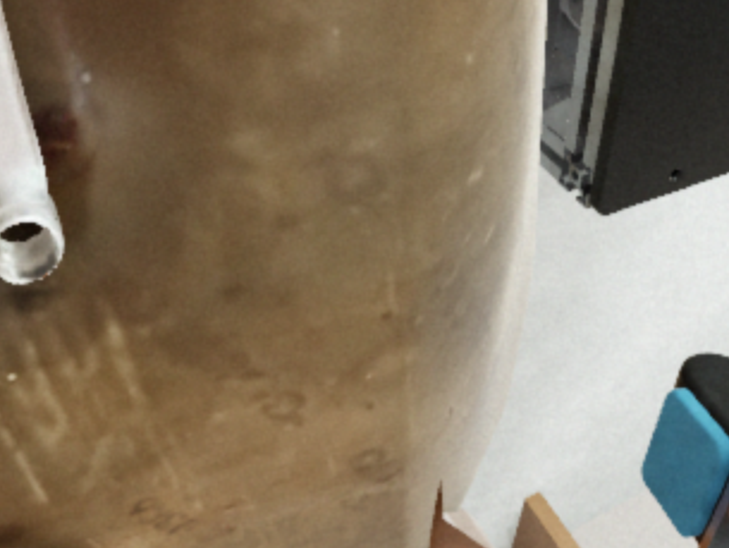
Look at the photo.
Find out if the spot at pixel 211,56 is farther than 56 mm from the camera Yes.
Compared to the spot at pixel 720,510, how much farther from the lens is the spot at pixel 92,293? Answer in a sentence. The extra depth of the spot at pixel 92,293 over the spot at pixel 720,510 is 47 mm.
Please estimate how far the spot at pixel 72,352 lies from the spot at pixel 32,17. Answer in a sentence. The estimated distance from the spot at pixel 32,17 to the spot at pixel 72,352 is 78 mm.
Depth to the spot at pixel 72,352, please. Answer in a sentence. The distance from the camera to the spot at pixel 72,352 is 168 mm.
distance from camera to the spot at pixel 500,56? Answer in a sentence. In this image, the depth of the spot at pixel 500,56 is roughly 173 mm.
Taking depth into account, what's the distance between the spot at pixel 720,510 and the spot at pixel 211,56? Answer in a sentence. The distance of the spot at pixel 720,510 from the spot at pixel 211,56 is about 118 mm.
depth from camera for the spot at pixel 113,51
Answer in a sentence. Measured from the camera, the spot at pixel 113,51 is 129 mm away.
